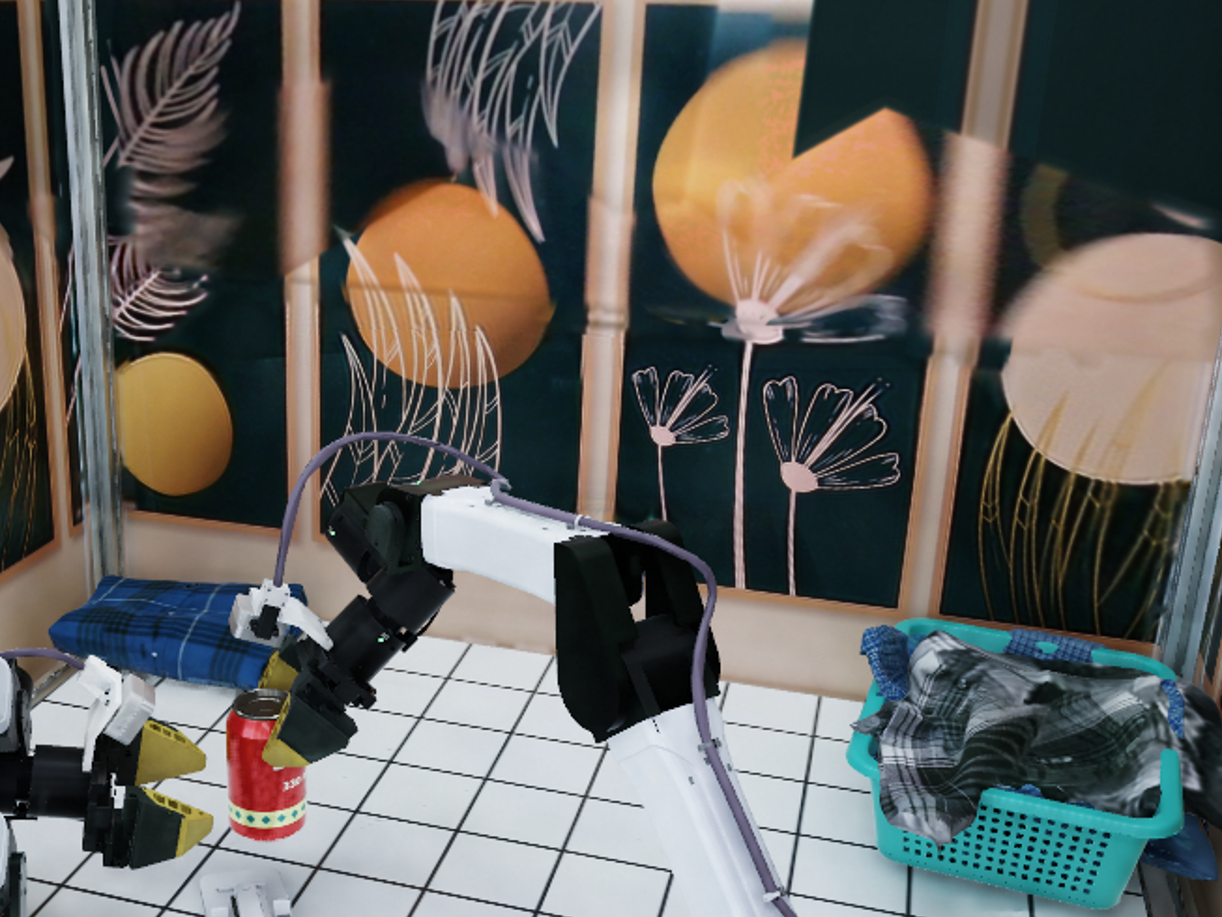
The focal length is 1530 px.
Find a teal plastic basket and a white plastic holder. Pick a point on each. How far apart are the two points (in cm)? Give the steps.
Teal plastic basket: pixel (1110, 869), depth ≈ 127.6 cm
White plastic holder: pixel (247, 910), depth ≈ 125.9 cm
Offset in the image plane ≈ 71.9 cm
Depth offset = 127.6 − 125.9 = 1.7 cm
Total distance = √(offset in the image plane² + depth offset²) = √(71.9² + 1.7²) = 71.9 cm
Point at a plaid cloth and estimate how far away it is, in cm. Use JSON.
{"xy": [931, 766], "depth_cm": 129.7}
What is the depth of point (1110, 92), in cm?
142.1
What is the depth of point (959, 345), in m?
1.533
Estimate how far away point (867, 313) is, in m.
1.551
